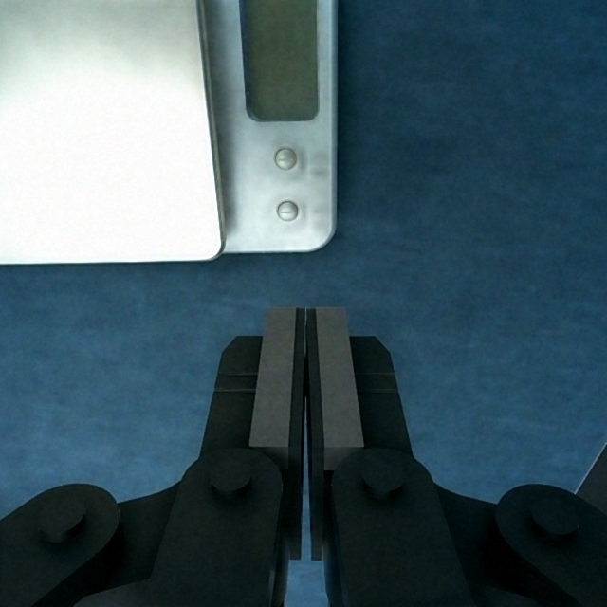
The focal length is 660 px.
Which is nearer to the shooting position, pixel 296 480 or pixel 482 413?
pixel 296 480

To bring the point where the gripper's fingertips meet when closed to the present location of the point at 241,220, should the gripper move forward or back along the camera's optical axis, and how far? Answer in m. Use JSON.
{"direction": "forward", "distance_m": 0.036}

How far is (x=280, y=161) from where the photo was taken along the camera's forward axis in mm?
143

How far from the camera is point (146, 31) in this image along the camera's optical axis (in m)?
0.123

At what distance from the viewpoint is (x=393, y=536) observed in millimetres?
71

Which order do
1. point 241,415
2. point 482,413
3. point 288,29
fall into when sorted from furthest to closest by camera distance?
1. point 482,413
2. point 288,29
3. point 241,415

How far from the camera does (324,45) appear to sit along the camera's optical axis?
13.1cm

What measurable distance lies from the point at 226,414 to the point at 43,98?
7.7cm

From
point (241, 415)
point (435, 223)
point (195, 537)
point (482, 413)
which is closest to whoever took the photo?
point (195, 537)

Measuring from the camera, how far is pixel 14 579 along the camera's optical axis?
0.218 ft

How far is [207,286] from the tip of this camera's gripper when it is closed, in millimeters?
64

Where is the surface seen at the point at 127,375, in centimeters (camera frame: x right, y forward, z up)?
(-5.0, 18.7, -2.0)

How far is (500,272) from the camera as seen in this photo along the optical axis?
0.169 metres

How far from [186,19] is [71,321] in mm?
89

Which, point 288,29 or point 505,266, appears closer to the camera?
point 288,29

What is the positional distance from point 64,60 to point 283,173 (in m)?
0.049

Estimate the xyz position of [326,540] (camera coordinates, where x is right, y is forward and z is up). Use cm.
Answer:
(0.3, 8.2, -2.9)

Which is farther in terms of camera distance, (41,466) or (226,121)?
(41,466)

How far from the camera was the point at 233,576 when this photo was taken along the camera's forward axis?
0.067 m

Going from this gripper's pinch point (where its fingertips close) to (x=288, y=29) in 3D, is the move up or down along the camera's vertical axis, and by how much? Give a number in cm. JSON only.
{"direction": "up", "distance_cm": 6.6}

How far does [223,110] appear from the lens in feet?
0.453

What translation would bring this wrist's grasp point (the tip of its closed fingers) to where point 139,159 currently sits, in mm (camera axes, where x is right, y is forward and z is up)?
(-34, 20, 42)

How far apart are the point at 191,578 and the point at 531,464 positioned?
0.161 metres

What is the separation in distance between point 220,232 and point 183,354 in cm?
5.1

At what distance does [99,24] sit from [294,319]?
6.6 cm

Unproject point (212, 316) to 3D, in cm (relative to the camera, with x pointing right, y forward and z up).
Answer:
(-2.4, 17.6, -0.3)

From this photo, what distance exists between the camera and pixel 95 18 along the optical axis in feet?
0.399
